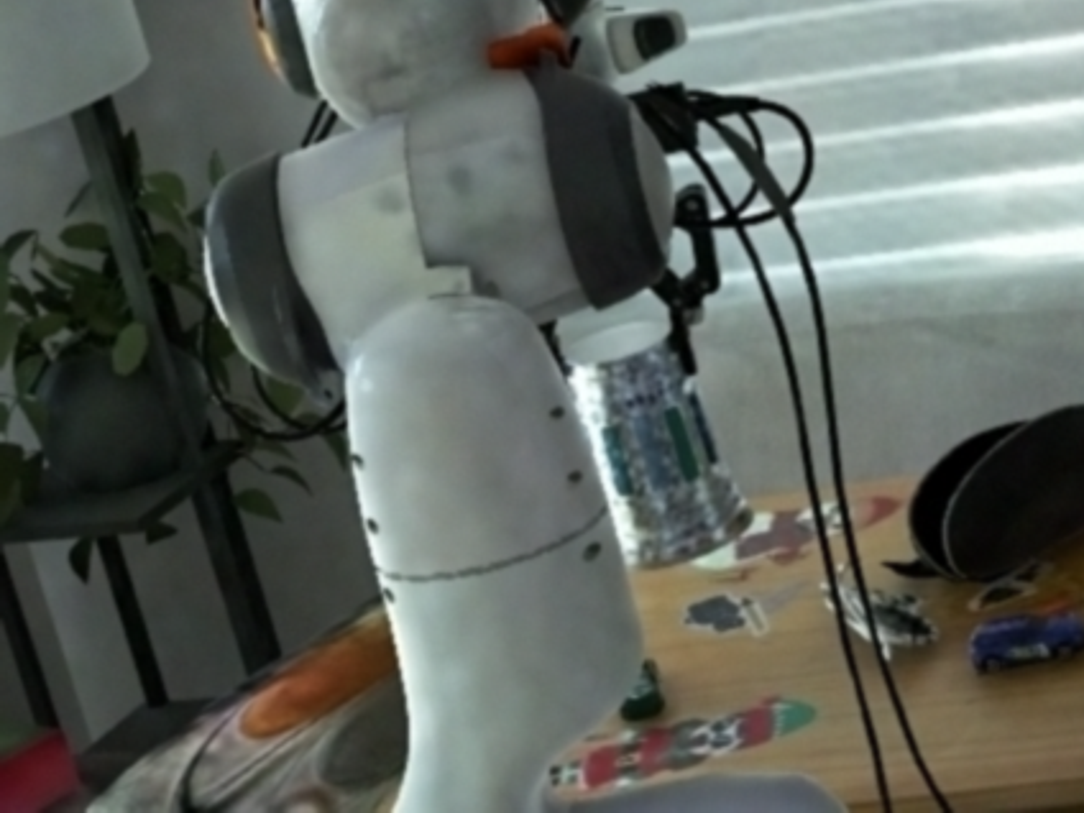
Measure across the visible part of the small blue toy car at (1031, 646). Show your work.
Real size ≈ 3.0 cm
Opposite edges: (1026, 613), (1035, 664)
Size in pixels = sqrt((1035 - 1026)^2 + (664 - 613)^2) = 52 px
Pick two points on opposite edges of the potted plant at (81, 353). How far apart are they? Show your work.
Real size ≈ 23.9 cm
Opposite edges: (50, 250), (124, 490)
Size in pixels = sqrt((124 - 50)^2 + (490 - 250)^2) = 251 px
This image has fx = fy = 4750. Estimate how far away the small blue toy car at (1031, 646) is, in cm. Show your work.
Distance from the camera = focal length * real size / size in pixels = 4750 * 3.0 / 52 = 274.0 cm
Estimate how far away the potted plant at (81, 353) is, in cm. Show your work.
Distance from the camera = focal length * real size / size in pixels = 4750 * 23.9 / 251 = 452.3 cm
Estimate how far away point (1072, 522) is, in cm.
285.5
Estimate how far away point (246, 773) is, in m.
3.856
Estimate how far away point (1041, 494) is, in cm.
282.6
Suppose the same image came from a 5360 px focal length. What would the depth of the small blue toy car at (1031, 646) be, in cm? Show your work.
Distance from the camera = focal length * real size / size in pixels = 5360 * 3.0 / 52 = 309.2 cm
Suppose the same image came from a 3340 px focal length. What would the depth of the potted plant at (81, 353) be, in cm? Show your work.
Distance from the camera = focal length * real size / size in pixels = 3340 * 23.9 / 251 = 318.0 cm
